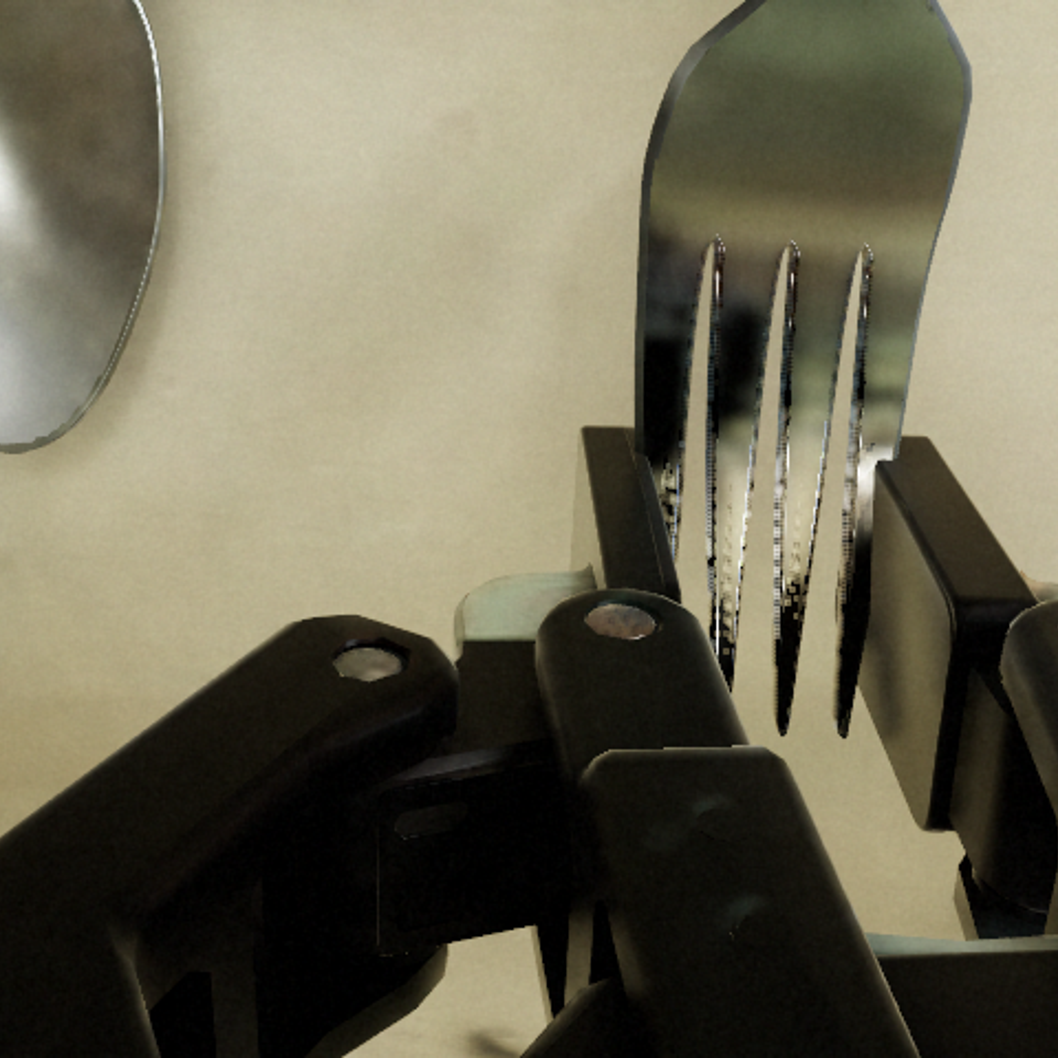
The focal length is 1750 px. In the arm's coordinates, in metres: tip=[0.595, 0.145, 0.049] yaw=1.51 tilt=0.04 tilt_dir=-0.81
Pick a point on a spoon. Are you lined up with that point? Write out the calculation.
Spoon: at (1, 173)
Spot straight below the gripper: (685, 312)
Offset right in the image ≈ -0.082 m
Offset up in the image ≈ 0.019 m
Image right, in the arm's axes = (cos(yaw), sin(yaw)) = (cos(1.51), sin(1.51)) = (0.061, 0.998)
Image up, in the arm's axes = (-sin(yaw), cos(yaw)) = (-0.998, 0.061)
Move = offset right × image right + offset up × image up = -0.082 × (0.061, 0.998) + 0.019 × (-0.998, 0.061) = (-0.024, -0.081) m
New position = tip + move = (0.595, 0.145) + (-0.024, -0.081) = (0.571, 0.064) m
Length of the move = √((-0.024)² + (-0.081)²) = 0.084 m
Lined up (within 0.02 m)? 0.084 ≥ 0.02, so no
